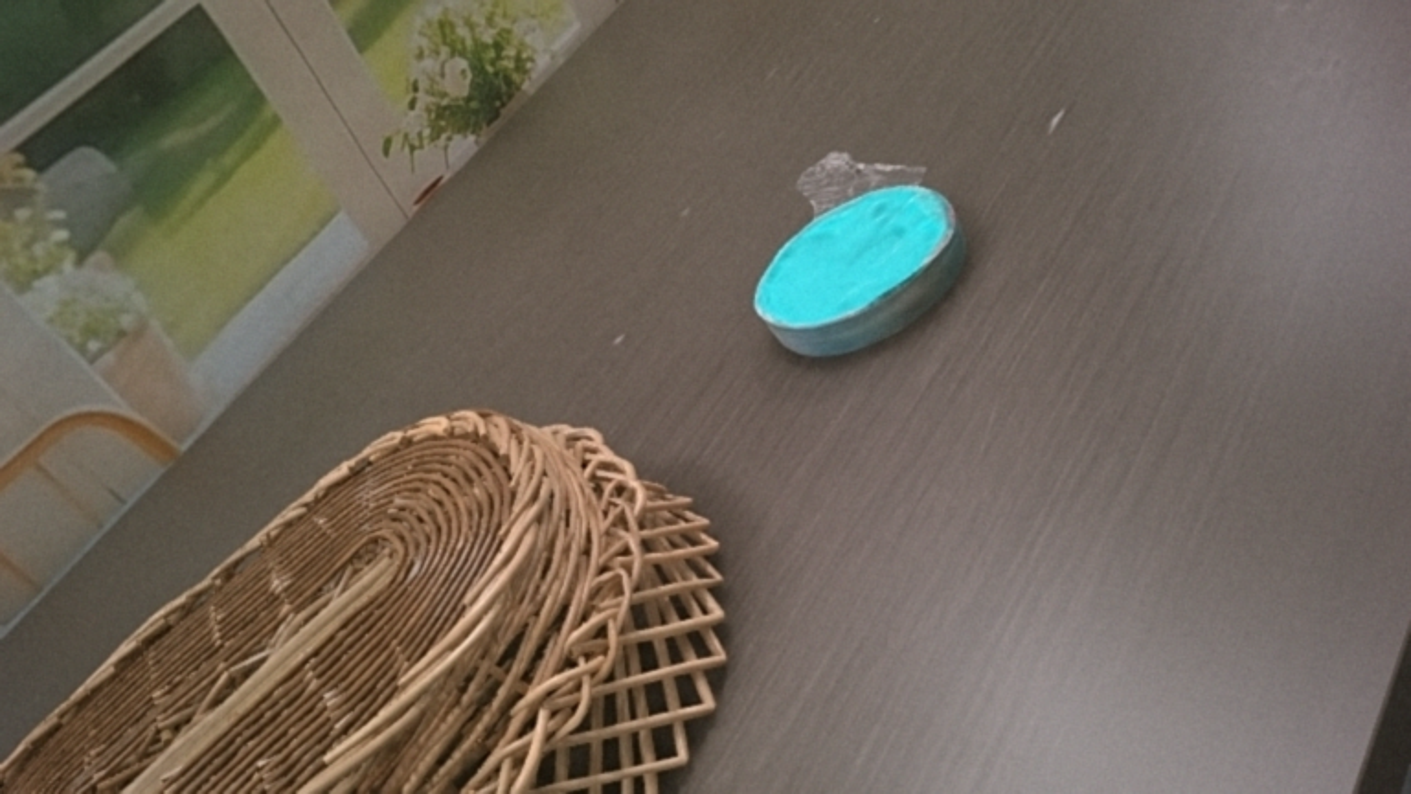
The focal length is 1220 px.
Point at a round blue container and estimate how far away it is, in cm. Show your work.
Pixel: (809, 304)
Edge pixels: (764, 321), (958, 223)
Apparent size = √((958 - 764)² + (321 - 223)²) = 217 px
Physical size ≈ 8.6 cm
Depth = focal length × physical size / apparent size = 1220 × 8.6 / 217 = 48.4 cm
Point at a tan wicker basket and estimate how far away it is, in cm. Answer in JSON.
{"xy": [361, 603], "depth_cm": 38.9}
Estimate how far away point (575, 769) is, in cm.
39.0
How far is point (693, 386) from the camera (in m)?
0.524
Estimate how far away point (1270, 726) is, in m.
0.278
